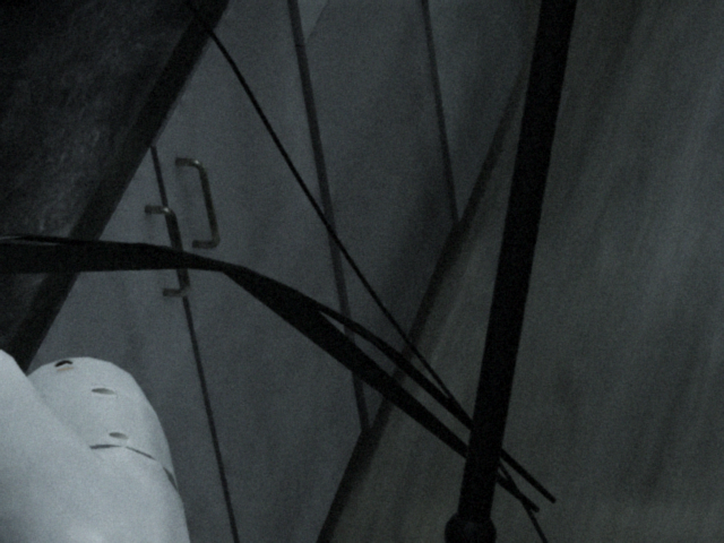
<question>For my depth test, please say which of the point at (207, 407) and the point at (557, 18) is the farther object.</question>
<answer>the point at (207, 407)</answer>
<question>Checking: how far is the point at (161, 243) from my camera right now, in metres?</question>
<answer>approximately 2.86 m</answer>
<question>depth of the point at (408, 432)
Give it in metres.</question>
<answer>approximately 3.69 m</answer>
